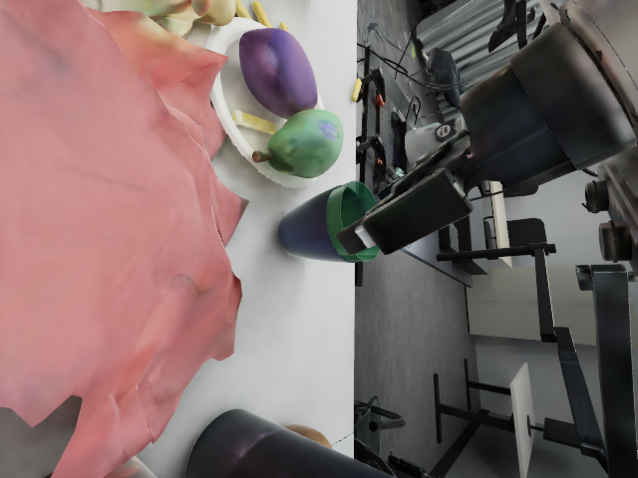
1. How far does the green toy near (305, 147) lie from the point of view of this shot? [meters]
0.263
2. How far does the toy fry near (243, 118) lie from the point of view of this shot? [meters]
0.274
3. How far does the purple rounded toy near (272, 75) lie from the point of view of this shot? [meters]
0.258
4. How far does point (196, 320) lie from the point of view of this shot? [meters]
0.172
